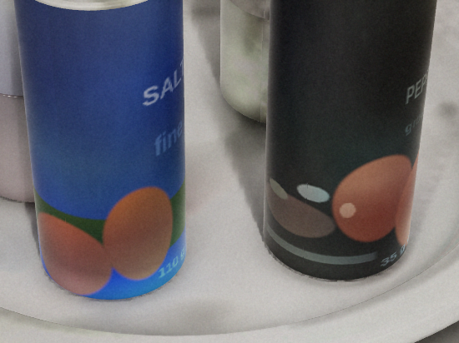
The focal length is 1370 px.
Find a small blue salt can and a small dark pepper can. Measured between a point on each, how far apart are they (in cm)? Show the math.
Small blue salt can: pixel (127, 116), depth ≈ 32.9 cm
Small dark pepper can: pixel (322, 221), depth ≈ 35.8 cm
Difference across the image ≈ 5.6 cm
Depth difference = 35.8 - 32.9 = 2.9 cm
Total distance = √(difference across the image² + depth difference²) = √(5.6² + 2.9²) = 6.3 cm
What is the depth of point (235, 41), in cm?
41.9
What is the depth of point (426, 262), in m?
0.376
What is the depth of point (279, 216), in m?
0.368
